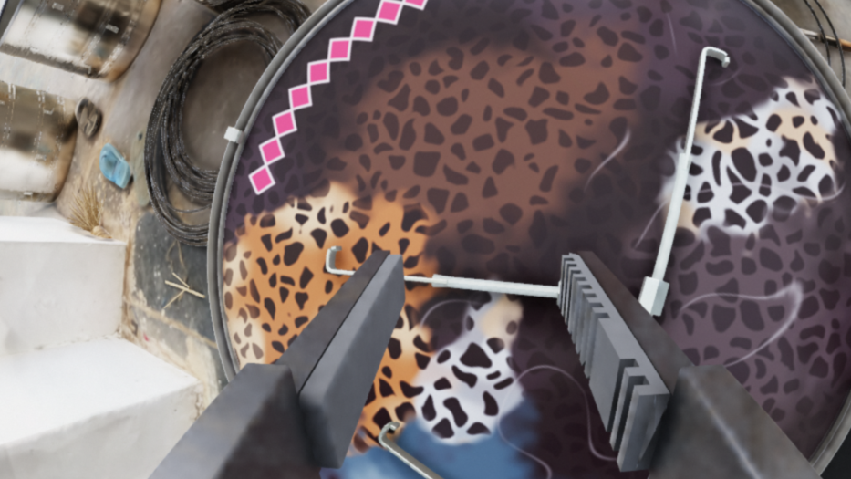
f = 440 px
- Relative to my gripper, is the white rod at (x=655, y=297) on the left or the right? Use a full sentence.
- In the photo, the white rod at (x=655, y=297) is found to the right of the gripper.
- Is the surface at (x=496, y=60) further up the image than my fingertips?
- Yes.
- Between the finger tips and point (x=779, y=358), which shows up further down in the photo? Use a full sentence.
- Point (x=779, y=358) is further down in the photo.
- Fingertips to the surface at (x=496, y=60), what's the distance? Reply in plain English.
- Straight-line range from the fingertips to the surface at (x=496, y=60): 161 mm.
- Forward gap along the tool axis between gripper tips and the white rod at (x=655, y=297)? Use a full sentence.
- The white rod at (x=655, y=297) lies ahead of the gripper tips, along the gripper axis, by 81 mm.
